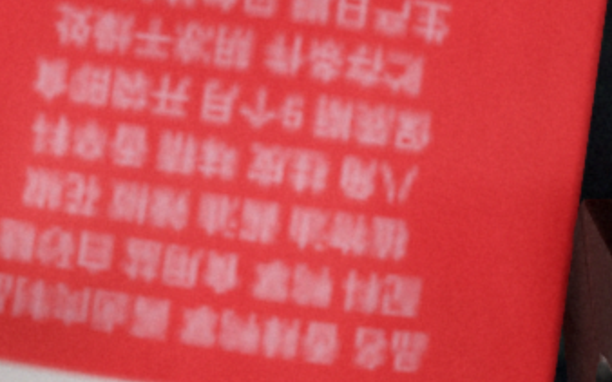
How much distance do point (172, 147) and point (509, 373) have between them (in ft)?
0.12

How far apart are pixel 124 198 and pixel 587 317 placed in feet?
0.14

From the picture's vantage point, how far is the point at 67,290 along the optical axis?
12.3cm

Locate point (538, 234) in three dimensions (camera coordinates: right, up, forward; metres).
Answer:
(0.022, -0.004, 0.128)

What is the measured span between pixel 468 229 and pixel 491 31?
0.060ft

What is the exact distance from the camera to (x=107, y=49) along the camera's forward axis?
12.2 cm

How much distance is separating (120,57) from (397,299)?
0.03 m

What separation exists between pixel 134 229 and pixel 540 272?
3.8 cm

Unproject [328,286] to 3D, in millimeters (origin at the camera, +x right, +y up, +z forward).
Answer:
(2, -9, 122)

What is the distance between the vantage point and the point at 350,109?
12.1cm

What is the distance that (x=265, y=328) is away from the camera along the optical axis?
12.2 cm

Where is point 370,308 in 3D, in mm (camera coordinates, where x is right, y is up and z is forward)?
(6, -11, 123)

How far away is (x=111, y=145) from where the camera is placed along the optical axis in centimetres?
12.3

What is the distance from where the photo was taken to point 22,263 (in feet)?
0.41

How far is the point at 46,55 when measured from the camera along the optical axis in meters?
0.12

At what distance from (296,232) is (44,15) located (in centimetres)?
3.0

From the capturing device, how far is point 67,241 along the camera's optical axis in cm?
12.3

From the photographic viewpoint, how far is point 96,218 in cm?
12.3
